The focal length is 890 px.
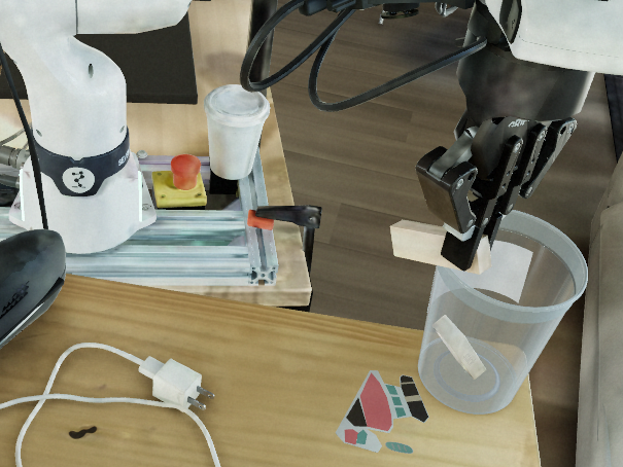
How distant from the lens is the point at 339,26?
542mm

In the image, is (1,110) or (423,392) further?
(1,110)

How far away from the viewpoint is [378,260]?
7.501 feet

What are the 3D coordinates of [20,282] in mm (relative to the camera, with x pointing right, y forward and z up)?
(-229, 693, -38)

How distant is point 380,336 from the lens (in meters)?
0.780

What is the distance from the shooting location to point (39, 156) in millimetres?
1048

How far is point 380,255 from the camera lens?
230.3 cm

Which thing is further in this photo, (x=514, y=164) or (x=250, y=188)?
(x=250, y=188)

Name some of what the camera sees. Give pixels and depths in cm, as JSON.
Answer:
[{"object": "clear plastic container", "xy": [478, 378], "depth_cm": 69.3}, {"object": "white charging cable", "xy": [154, 364], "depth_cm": 69.5}, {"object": "white lidded container", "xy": [236, 124], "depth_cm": 119.7}]

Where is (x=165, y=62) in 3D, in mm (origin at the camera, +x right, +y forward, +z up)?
(-253, 1534, 296)

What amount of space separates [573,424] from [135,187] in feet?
4.105

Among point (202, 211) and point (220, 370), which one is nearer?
point (220, 370)

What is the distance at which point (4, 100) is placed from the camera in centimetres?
141.6

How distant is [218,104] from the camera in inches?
47.92

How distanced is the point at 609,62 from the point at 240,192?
884mm

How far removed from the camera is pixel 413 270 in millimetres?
2278

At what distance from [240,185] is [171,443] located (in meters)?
0.651

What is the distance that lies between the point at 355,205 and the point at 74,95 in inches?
59.84
